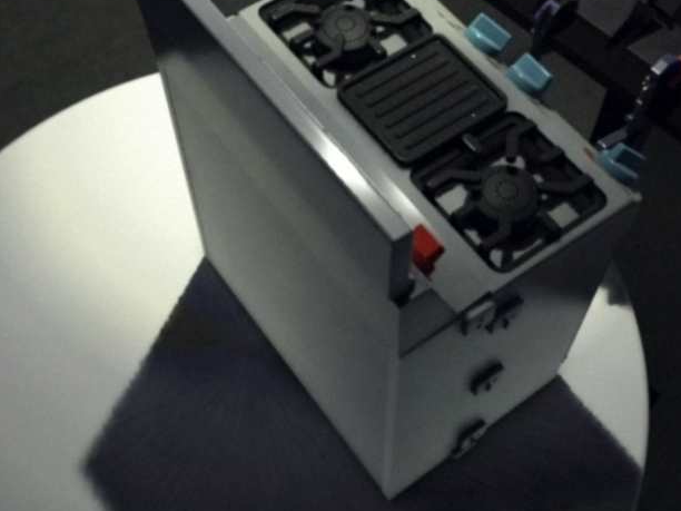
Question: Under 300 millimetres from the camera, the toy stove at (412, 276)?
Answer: nope

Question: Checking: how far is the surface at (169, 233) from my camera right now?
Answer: approx. 1198 millimetres

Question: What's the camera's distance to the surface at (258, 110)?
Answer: approx. 673 millimetres

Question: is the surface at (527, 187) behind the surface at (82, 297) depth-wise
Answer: nope

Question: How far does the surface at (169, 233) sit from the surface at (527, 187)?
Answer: approx. 548 millimetres

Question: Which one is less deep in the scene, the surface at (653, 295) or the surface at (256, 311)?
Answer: the surface at (256, 311)

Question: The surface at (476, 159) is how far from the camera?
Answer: approx. 841 millimetres

